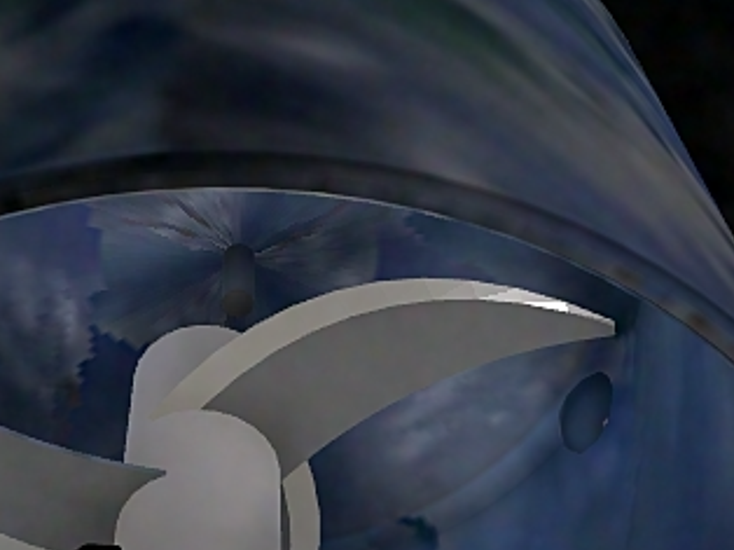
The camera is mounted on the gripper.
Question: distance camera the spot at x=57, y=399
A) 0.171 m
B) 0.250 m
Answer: A) 0.171 m

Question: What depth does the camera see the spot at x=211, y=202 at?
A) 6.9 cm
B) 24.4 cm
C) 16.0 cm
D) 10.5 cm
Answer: C) 16.0 cm

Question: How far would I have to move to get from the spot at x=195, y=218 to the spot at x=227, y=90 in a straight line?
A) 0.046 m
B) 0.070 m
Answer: B) 0.070 m

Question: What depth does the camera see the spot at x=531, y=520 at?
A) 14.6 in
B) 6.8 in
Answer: B) 6.8 in

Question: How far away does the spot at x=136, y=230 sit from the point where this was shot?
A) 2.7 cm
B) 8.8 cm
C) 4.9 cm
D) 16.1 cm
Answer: D) 16.1 cm

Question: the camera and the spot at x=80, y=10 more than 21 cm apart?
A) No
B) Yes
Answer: A) No

